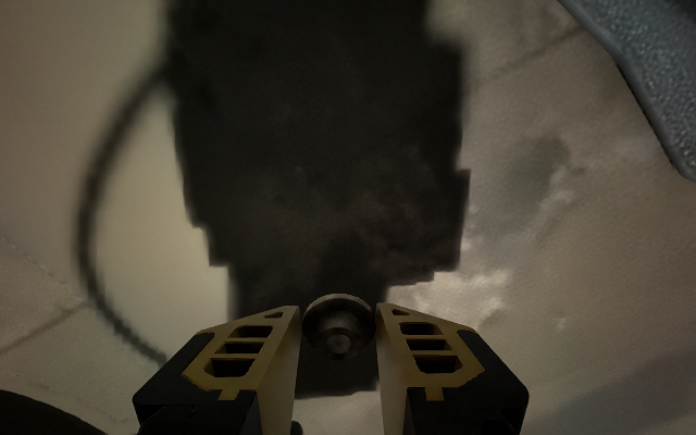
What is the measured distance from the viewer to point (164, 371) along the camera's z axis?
106 millimetres

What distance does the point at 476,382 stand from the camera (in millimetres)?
100

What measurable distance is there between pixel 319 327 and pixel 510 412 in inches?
2.95

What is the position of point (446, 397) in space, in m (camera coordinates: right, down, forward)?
(0.020, 0.037, 0.095)

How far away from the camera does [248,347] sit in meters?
0.124

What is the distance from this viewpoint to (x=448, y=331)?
0.130 meters

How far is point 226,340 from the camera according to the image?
0.408 ft

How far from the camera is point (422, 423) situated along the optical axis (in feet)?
0.295

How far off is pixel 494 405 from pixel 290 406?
0.235ft

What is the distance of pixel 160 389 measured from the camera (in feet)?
0.320

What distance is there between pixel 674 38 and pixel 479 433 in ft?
0.428

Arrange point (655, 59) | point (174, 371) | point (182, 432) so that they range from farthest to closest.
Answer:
point (655, 59)
point (174, 371)
point (182, 432)

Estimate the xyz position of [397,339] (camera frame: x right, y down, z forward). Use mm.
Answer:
(13, 33, 123)

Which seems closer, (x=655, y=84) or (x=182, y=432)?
(x=182, y=432)

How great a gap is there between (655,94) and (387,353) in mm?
119

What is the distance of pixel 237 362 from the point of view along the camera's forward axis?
0.114 m

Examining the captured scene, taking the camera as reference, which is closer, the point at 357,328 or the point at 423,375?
the point at 423,375

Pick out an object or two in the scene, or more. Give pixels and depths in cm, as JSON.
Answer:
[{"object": "dark cylinder", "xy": [344, 325], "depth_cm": 15.0}]
